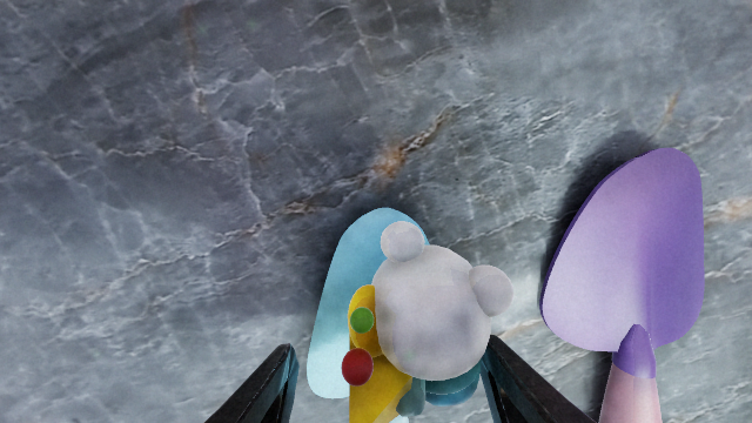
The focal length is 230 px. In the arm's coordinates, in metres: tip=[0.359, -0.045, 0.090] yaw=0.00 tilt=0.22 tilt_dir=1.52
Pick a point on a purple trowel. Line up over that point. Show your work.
Purple trowel: pixel (625, 273)
Spot straight below the gripper: (385, 348)
Offset right in the picture ≈ 0.106 m
Offset up in the picture ≈ 0.022 m
Picture right, in the arm's axes = (cos(yaw), sin(yaw)) = (cos(0.00), sin(0.00)) = (1.000, 0.000)
Picture up, in the arm's axes = (-sin(yaw), cos(yaw)) = (0.000, 1.000)
Move = offset right × picture right + offset up × picture up = 0.106 × (1.000, 0.000) + 0.022 × (0.000, 1.000) = (0.106, 0.022) m
Goal = tip + move = (0.359, -0.045) + (0.106, 0.022) = (0.465, -0.023) m
Length of the move = √(0.106² + 0.022²) = 0.108 m
Lined up already (within 0.02 m)? 0.108 ≥ 0.02, so no
